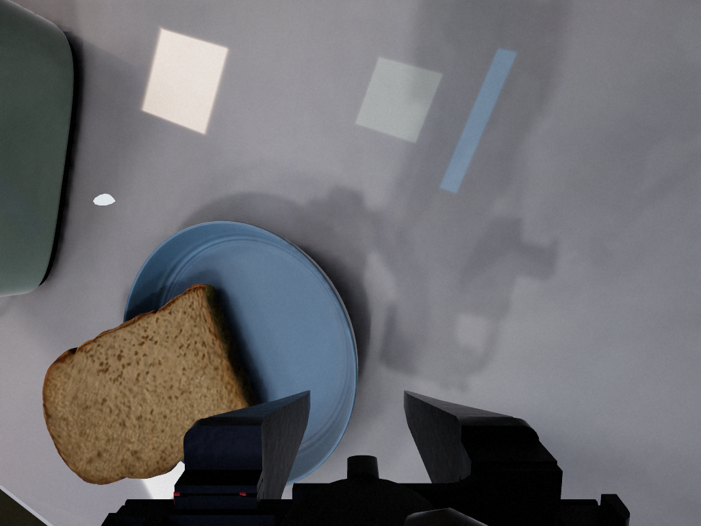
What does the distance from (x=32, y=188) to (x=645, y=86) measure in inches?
18.79

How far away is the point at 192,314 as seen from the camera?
265 millimetres

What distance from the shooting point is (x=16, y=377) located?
387 mm

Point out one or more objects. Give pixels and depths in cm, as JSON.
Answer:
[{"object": "brown bread slice", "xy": [118, 391], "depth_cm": 25.8}]

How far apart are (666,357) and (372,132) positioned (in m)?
0.235

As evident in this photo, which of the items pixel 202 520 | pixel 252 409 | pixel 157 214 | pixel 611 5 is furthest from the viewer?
pixel 157 214

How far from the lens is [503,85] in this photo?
8.39 inches

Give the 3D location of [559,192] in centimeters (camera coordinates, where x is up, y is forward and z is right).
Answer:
(4.5, 20.9, 13.2)

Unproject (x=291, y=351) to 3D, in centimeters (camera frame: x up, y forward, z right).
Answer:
(-7.2, 26.9, -4.8)

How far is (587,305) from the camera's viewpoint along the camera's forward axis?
0.686 feet

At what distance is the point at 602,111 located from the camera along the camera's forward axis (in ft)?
0.652

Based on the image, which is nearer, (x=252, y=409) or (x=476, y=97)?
(x=252, y=409)

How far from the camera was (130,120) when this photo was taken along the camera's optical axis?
30.7cm

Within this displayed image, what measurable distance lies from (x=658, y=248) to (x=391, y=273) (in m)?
0.160

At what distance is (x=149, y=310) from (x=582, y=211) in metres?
0.344

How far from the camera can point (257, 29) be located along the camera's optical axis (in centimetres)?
26.1

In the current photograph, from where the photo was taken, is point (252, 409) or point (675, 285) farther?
point (675, 285)

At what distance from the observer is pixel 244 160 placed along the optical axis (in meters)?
0.274
